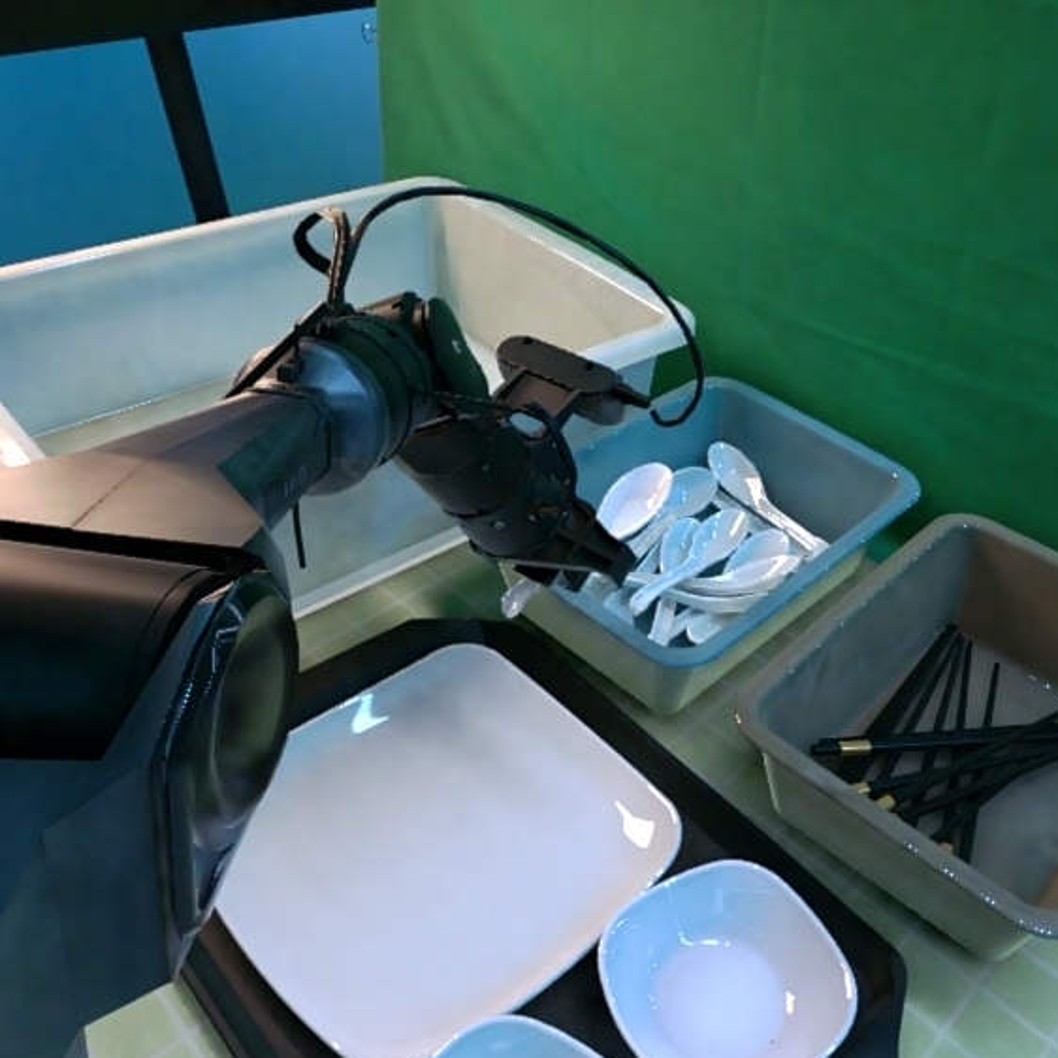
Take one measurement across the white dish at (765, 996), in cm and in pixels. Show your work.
Physical size ≈ 12.7 cm
Edges: (630, 1047), (818, 921)
Size in the image = √((818 - 630)² + (1047 - 921)²) = 226 px
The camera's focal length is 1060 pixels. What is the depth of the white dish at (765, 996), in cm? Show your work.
Distance = focal length × physical size / size in the image = 1060 × 12.7 / 226 = 59.6 cm
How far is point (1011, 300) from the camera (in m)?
0.753
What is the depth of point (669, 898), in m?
0.605
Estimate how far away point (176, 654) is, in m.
0.213
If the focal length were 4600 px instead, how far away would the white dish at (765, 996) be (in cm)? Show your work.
Distance = focal length × physical size / size in the image = 4600 × 12.7 / 226 = 258.5 cm
